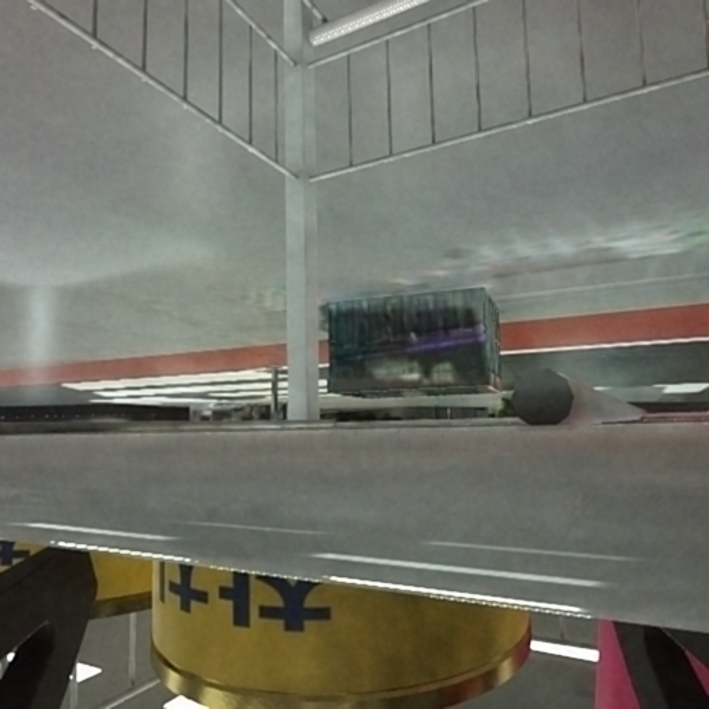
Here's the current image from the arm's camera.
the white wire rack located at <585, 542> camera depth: 27mm
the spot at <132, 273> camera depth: 1202mm
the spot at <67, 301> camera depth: 1455mm
